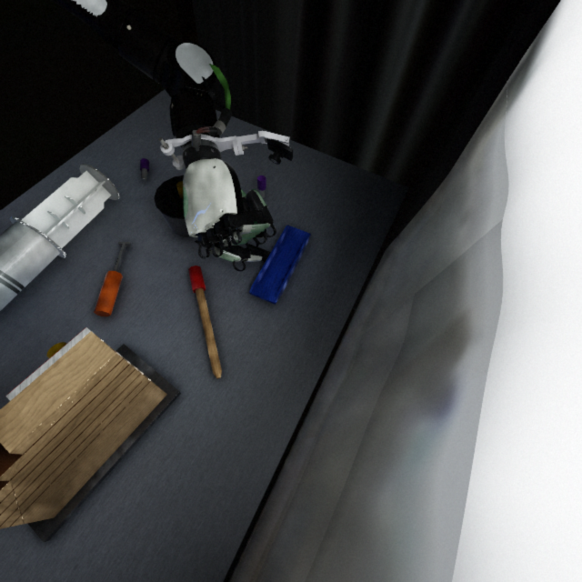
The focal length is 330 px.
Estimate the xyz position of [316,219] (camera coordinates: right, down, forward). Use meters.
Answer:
(0.046, -0.131, 0.602)

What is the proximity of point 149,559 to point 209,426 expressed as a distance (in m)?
0.142

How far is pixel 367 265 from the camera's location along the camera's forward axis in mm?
559

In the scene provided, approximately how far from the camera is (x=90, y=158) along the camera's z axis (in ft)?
2.098

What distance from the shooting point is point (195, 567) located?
0.352m

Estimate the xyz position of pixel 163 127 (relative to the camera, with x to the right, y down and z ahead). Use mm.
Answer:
(-272, -348, 699)

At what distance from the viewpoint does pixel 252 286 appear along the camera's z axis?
0.499 meters

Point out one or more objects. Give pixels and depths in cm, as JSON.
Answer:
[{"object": "tray", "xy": [280, 270], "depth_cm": 53.6}, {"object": "upright wooden block", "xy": [69, 431], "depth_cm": 28.8}, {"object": "syringe", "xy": [58, 221], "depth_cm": 49.7}, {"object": "red-tipped wooden stick", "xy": [214, 354], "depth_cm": 45.3}]

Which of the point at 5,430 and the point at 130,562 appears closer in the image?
the point at 5,430

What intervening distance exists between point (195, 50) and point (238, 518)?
1.887 ft

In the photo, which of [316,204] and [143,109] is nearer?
[316,204]

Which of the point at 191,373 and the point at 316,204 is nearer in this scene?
the point at 191,373

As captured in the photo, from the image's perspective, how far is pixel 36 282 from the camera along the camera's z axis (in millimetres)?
503

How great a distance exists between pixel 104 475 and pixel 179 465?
0.083m

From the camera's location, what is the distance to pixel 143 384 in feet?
1.161

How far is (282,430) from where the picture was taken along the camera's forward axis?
42.4 cm

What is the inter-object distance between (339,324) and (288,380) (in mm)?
117

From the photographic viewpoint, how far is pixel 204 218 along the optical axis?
0.408m
